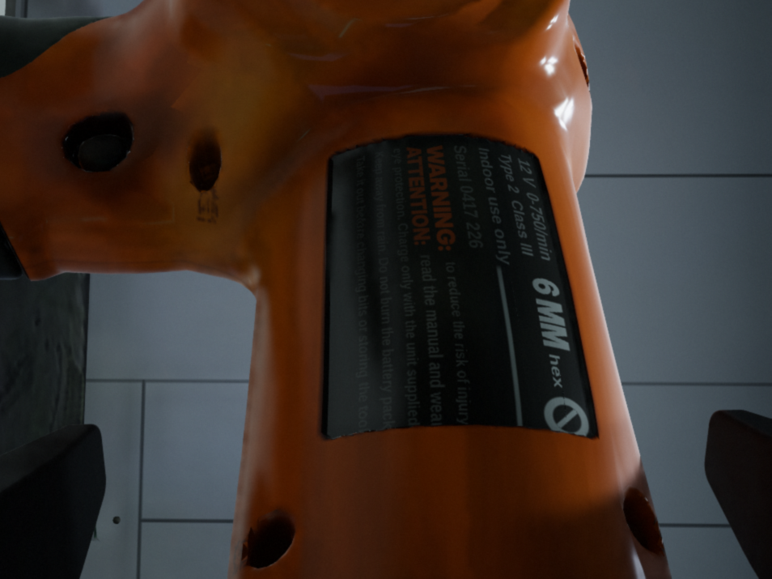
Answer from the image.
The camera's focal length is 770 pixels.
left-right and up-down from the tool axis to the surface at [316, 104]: left: 0.01 m; up: 0.05 m
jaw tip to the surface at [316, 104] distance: 0.05 m
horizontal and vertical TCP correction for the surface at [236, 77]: left: 0.02 m; up: 0.05 m
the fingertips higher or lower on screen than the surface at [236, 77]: lower
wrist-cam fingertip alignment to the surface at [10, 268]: left: 0.06 m; up: 0.02 m
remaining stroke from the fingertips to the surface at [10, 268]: 0.02 m
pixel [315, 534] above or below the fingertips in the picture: below
